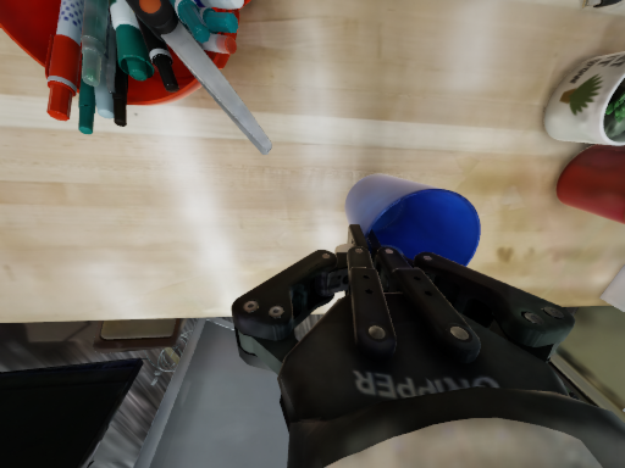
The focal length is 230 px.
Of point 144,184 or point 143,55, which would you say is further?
point 144,184

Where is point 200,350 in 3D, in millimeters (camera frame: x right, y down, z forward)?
(-560, 585, 1152)

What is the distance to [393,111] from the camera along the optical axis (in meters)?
0.242

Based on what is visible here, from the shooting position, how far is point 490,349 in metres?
0.073

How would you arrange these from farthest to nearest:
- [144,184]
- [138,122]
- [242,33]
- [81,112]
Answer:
[144,184], [138,122], [242,33], [81,112]

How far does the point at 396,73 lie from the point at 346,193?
0.419 ft

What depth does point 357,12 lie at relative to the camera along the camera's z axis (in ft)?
0.665

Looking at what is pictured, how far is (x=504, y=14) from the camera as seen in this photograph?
21.3cm

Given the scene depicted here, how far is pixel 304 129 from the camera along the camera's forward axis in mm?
242

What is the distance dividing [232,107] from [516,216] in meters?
0.381

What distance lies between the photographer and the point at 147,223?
27.2cm

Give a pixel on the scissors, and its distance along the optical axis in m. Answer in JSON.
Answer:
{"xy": [176, 39], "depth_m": 0.133}

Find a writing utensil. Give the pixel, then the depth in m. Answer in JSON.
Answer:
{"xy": [94, 63], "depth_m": 0.133}

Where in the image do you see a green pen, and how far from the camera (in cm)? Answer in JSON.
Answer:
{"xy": [89, 100], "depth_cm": 13.6}

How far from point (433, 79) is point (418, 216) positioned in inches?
5.64

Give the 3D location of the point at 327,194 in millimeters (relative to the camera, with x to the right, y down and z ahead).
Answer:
(18, -48, 277)

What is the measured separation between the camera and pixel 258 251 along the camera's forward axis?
0.997 ft

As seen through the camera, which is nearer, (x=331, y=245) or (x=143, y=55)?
(x=143, y=55)

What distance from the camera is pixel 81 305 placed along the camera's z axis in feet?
1.034

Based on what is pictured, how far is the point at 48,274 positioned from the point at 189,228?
19.3 cm
